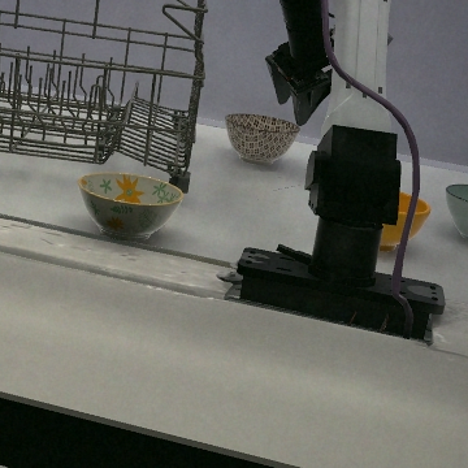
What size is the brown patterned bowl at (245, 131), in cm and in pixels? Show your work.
True size ≈ 9.9 cm
Opposite edges: (227, 135), (292, 144)
Size in pixels = √((292 - 227)² + (144 - 135)²) = 66 px
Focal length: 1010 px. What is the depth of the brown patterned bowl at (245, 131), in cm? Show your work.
Depth = focal length · true size / size in pixels = 1010 · 9.9 / 66 = 151.5 cm
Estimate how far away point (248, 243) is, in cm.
118.4
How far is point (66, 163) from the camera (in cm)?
142.6
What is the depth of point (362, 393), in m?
0.82
